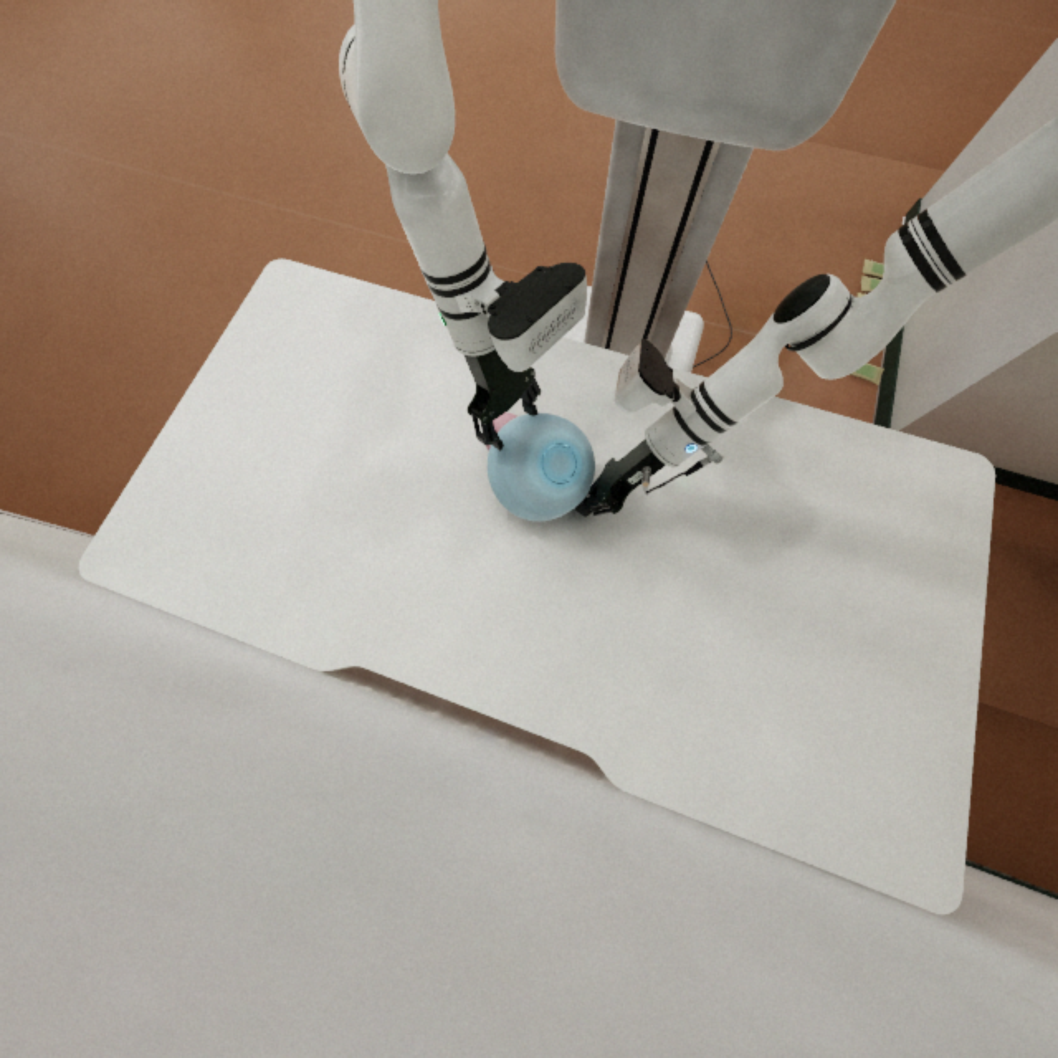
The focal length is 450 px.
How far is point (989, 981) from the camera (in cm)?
36.0
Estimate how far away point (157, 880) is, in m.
0.159
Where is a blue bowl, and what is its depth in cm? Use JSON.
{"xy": [539, 460], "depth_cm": 54.9}
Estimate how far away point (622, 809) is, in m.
0.470
